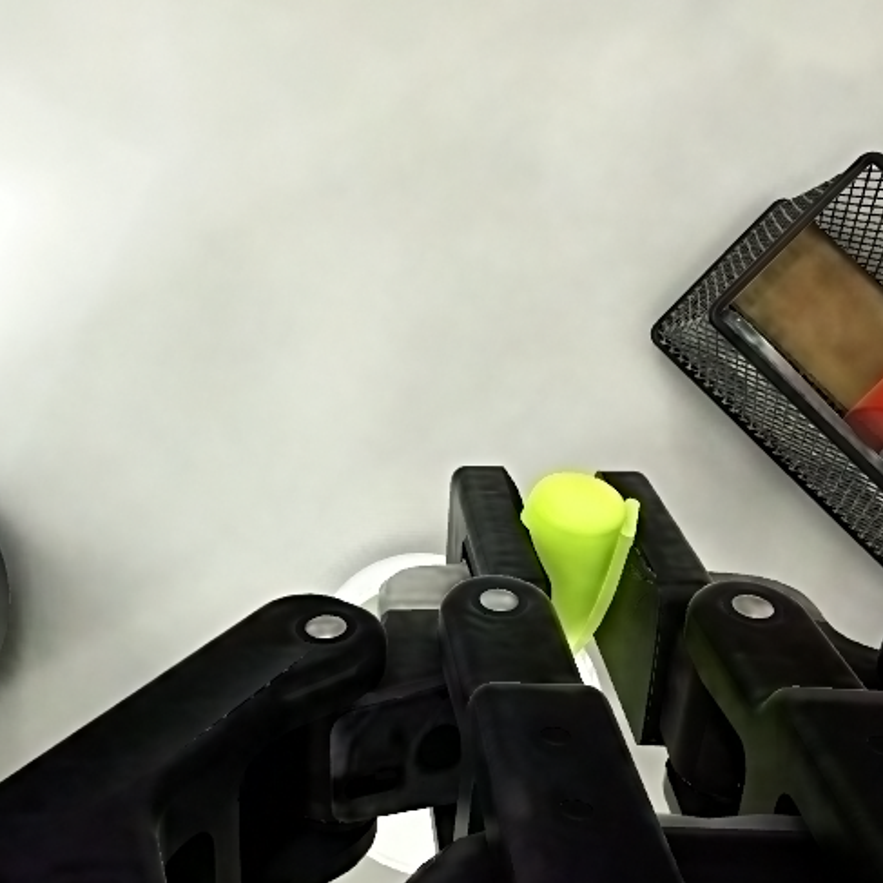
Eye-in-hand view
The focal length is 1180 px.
- Give me the depth of the black mesh holder near 773,232.
- 31.5 centimeters
- teleop check: sideways distance from claw to the black mesh holder near 773,232?
- right by 8.7 centimeters
